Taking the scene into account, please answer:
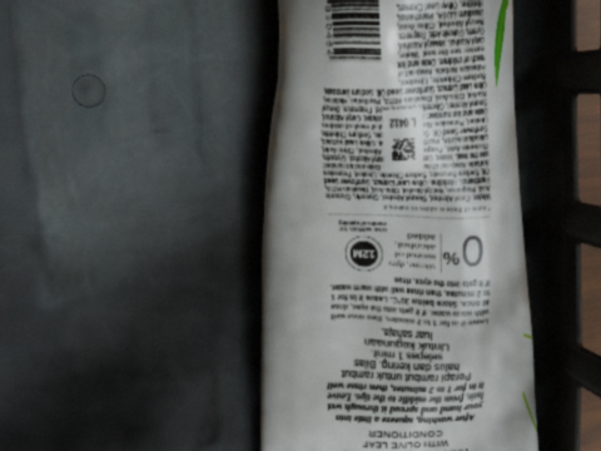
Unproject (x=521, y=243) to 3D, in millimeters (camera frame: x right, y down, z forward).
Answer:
(52, 4, 224)

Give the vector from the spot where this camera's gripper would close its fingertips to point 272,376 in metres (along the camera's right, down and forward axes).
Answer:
(-0.008, 0.025, 0.134)

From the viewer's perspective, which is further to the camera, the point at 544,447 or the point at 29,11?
the point at 544,447

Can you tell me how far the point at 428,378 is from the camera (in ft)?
0.743

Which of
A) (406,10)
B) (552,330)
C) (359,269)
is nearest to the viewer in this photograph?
(406,10)

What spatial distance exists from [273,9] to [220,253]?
62 millimetres

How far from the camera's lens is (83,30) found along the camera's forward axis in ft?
0.766

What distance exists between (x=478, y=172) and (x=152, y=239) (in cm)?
8.4

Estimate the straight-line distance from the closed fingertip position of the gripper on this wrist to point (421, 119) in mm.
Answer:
110

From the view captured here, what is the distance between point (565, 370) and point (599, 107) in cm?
8.2

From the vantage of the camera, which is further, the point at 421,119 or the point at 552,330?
the point at 552,330

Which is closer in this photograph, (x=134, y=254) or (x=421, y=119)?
(x=421, y=119)

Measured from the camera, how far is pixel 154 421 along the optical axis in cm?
24.8

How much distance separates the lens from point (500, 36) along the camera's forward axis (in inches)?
8.14

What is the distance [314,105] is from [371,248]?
0.117 ft

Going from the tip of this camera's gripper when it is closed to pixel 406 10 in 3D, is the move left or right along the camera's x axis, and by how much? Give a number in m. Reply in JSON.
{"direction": "right", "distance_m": 0.021}

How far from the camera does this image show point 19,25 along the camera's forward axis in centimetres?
23.2

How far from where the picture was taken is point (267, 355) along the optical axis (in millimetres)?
235

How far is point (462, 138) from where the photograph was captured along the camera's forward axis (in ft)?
0.677

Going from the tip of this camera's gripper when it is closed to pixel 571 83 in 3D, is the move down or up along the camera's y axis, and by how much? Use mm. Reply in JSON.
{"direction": "up", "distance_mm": 46}

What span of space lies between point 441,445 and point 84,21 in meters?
0.134

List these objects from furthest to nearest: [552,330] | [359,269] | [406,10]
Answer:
1. [552,330]
2. [359,269]
3. [406,10]

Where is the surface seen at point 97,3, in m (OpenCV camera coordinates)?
(-0.049, -0.053, 0.233)

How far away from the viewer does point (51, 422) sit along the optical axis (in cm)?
24.5

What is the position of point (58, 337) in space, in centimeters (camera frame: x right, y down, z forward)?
(-6.0, 2.8, 24.2)

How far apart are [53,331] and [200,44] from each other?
0.080m

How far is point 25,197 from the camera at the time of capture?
0.237m
